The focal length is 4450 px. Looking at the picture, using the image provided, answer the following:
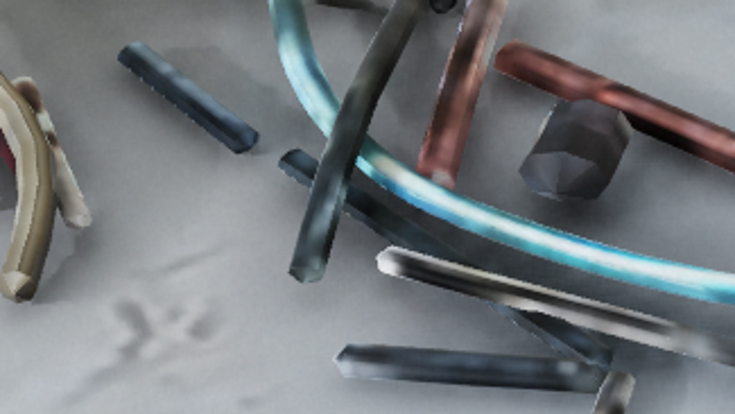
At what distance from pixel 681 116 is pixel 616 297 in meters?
0.037

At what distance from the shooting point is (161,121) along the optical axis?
599mm

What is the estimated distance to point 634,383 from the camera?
21.28 inches

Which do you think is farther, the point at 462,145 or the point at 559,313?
the point at 462,145

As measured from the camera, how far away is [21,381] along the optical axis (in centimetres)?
54.8

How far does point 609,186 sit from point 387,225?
33 millimetres

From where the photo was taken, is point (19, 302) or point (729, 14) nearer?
point (19, 302)

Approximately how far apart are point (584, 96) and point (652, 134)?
0.039 ft

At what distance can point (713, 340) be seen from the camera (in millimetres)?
541

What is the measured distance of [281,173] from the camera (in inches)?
23.09

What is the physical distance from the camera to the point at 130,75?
609mm

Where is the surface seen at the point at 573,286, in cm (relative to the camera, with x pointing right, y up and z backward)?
(2.6, -1.0, -56.2)

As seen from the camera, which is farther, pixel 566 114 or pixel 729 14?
pixel 729 14

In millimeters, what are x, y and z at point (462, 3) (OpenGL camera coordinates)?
(13, 28, -622)

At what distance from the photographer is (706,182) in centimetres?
58.1

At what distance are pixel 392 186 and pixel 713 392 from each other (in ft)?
0.181

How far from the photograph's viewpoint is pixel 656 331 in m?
0.543
